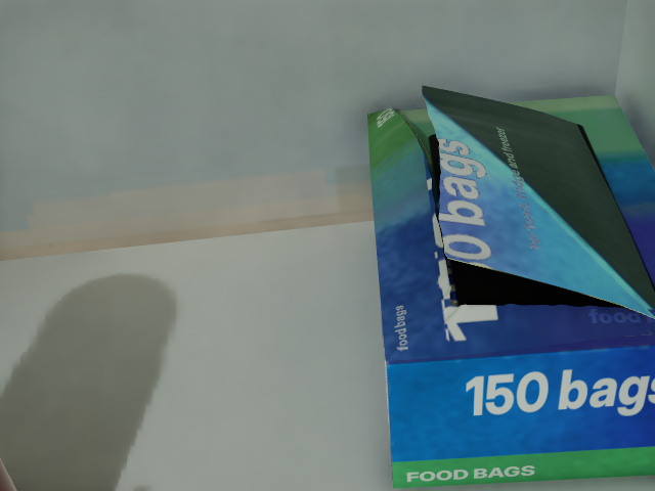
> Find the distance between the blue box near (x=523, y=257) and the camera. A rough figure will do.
Approximately 0.34 metres.
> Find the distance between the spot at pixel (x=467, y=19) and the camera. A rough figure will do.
Approximately 0.45 metres.
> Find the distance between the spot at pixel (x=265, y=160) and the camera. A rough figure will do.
Approximately 0.50 metres.
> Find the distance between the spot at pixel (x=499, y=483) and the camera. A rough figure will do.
Approximately 0.38 metres.
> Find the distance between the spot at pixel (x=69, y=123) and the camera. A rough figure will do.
Approximately 0.47 metres.
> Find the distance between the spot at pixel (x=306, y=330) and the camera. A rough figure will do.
Approximately 0.46 metres.
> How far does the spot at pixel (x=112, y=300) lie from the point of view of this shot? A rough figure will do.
Approximately 0.49 metres.
